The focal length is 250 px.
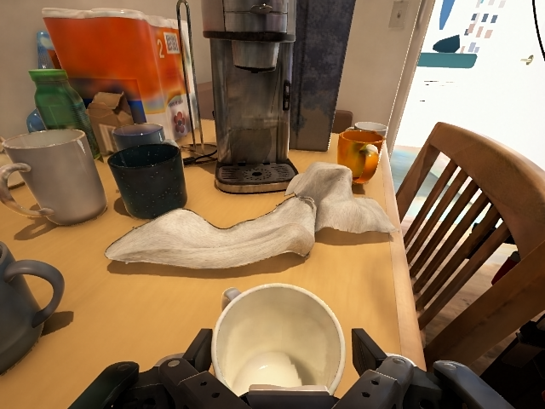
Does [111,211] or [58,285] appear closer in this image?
[58,285]

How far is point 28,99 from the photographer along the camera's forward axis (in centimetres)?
64.1

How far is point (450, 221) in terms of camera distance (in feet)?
1.608

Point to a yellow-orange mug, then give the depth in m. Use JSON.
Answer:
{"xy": [354, 147], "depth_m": 0.472}

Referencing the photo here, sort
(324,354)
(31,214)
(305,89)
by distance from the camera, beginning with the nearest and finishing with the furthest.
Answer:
(324,354), (31,214), (305,89)

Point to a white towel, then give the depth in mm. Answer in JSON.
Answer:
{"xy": [185, 232], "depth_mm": 321}

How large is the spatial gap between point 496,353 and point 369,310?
3.857 feet

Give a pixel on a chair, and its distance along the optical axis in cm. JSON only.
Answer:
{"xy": [490, 312], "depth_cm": 28.5}

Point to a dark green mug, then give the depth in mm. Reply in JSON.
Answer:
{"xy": [159, 190], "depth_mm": 380}

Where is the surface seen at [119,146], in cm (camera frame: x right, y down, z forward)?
(-26.4, -10.1, 43.3)

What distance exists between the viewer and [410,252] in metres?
0.616

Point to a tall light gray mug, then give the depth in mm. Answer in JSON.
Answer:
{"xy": [75, 188], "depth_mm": 362}

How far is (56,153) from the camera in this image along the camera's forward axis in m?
0.330

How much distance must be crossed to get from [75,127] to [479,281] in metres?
1.783

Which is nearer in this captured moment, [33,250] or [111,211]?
[33,250]

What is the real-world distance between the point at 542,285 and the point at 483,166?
0.838ft

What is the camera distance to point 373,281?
0.304 meters

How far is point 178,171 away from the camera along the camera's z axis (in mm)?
397

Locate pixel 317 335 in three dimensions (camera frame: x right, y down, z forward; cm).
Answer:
(3.2, 9.3, 17.9)

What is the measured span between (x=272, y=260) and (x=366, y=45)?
55.75 inches

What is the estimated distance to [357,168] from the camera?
0.491 m

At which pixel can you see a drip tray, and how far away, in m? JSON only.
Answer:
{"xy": [239, 175], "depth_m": 0.502}

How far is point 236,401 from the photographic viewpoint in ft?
0.262
